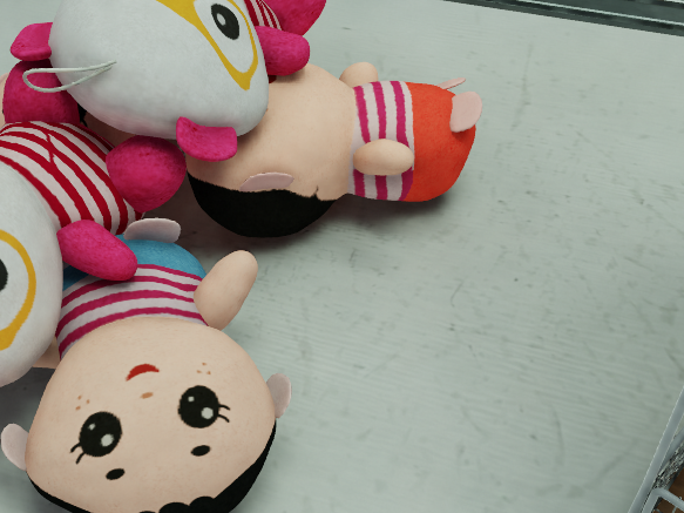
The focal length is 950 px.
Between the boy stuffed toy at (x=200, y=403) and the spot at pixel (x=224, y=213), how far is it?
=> ~16.4cm
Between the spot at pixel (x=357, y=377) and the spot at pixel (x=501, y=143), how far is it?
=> ~21.7cm
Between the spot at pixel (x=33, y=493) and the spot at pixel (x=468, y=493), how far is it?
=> ~22.6cm
